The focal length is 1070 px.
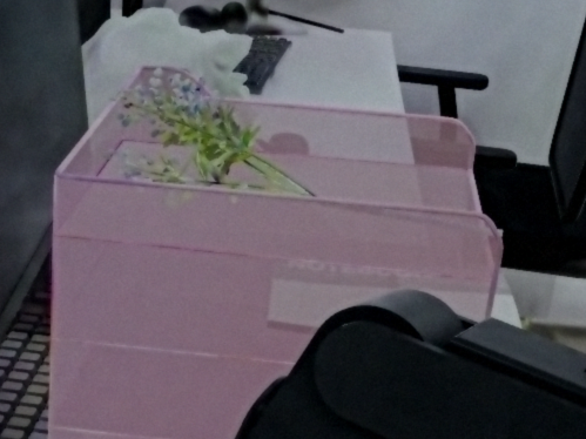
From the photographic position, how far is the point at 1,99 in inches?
34.31

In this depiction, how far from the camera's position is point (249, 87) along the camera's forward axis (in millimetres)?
2010

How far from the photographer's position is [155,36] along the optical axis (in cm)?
148.5

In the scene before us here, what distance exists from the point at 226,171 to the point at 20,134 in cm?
21.6

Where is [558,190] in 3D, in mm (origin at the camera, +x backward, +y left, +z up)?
(-2247, -535, 58)

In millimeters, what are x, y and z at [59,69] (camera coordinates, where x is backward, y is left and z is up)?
(-1086, 239, 154)

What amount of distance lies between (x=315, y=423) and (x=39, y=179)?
0.589 m

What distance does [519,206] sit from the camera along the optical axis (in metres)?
2.256

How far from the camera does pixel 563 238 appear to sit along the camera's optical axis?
2108 mm

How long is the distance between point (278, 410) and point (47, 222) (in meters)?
0.595

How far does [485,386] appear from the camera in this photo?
43.7cm

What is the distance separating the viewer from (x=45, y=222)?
1016mm

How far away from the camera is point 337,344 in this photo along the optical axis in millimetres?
461
